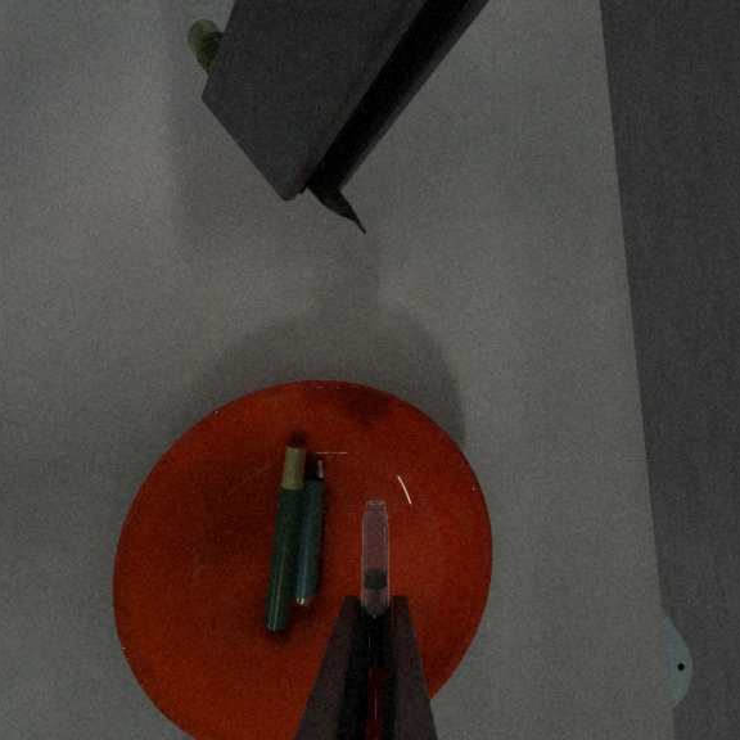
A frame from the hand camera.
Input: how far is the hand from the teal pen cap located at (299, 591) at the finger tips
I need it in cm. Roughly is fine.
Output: 8 centimetres
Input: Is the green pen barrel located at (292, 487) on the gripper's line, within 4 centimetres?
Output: Nope
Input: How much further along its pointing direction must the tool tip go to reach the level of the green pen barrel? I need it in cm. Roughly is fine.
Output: 6 centimetres
